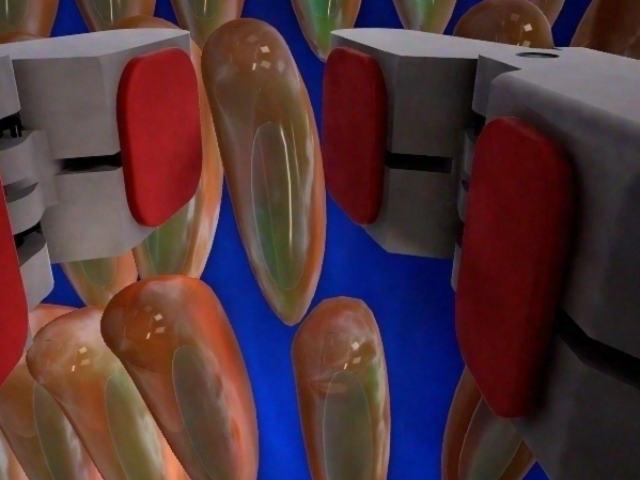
Seen from the camera, the spot at pixel x=494, y=289 lies at a depth of 6.8 cm.
The straight-line distance between the spot at pixel x=494, y=289 and the spot at pixel x=38, y=57 is 7.5 cm.
Comparing the spot at pixel x=512, y=237 and the spot at pixel x=433, y=250, the smaller distance from the camera belongs to the spot at pixel x=512, y=237.
From the viewpoint of this photo, the spot at pixel x=395, y=373 is 21.7 cm away.
Measured from the camera, the spot at pixel x=285, y=30 is 21.0 cm away.
